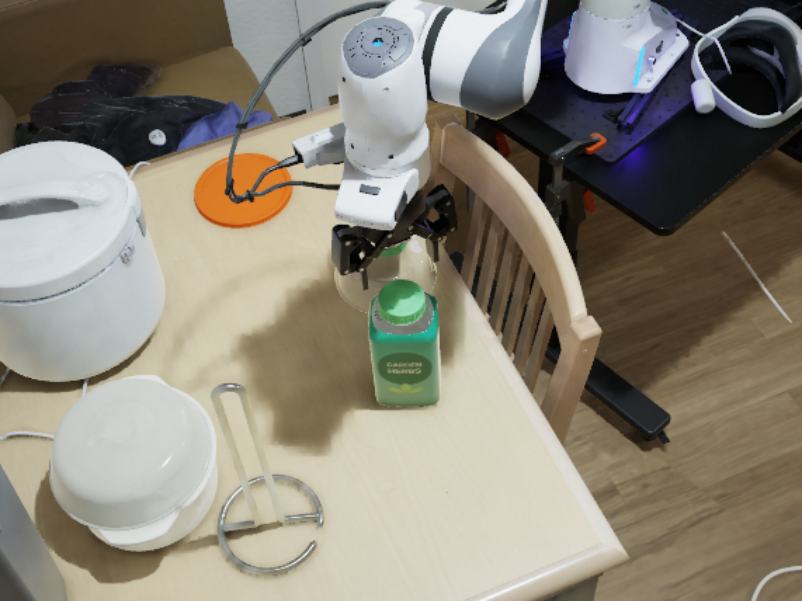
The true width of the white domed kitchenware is 0.19 m.
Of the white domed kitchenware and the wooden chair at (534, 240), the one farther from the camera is the wooden chair.
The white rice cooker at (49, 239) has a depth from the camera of 1.39 m.
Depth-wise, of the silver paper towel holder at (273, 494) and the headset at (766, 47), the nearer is the silver paper towel holder.
